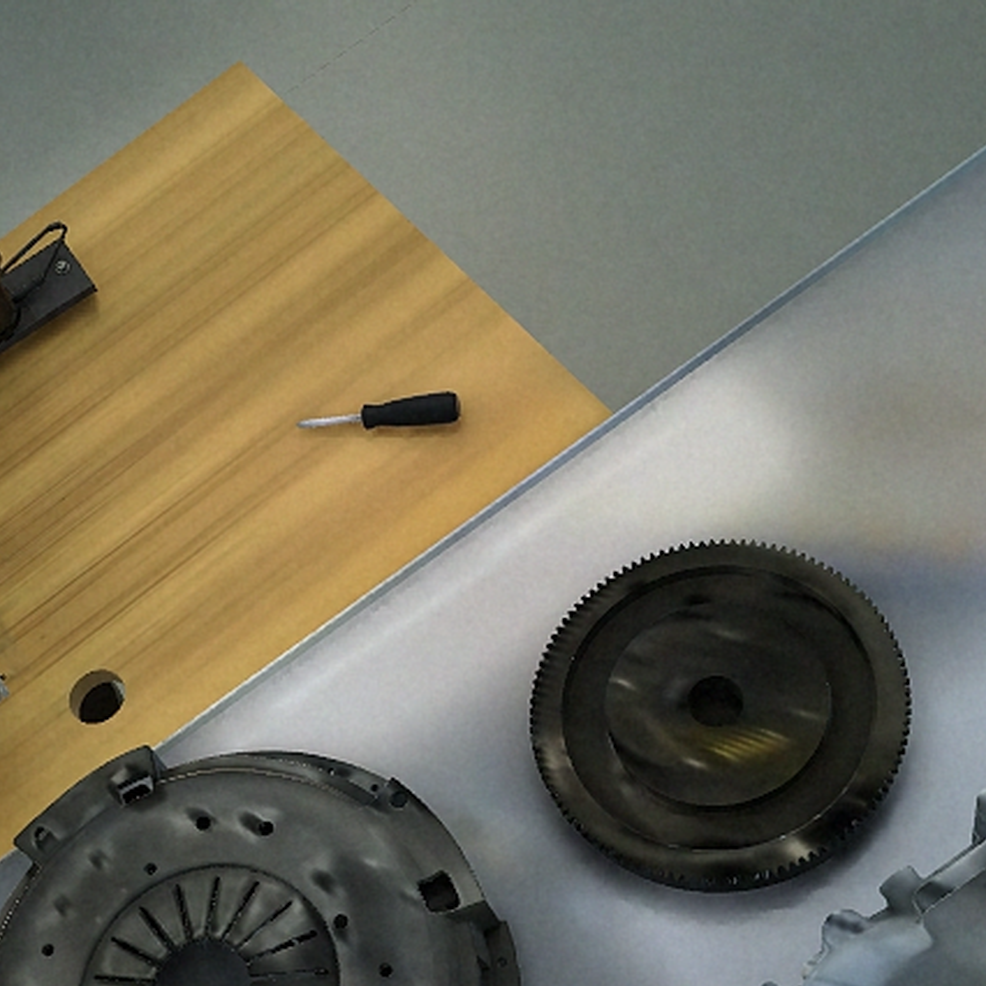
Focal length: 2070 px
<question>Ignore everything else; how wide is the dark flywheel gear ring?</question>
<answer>0.28m</answer>
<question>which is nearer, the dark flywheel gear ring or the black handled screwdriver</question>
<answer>The dark flywheel gear ring</answer>
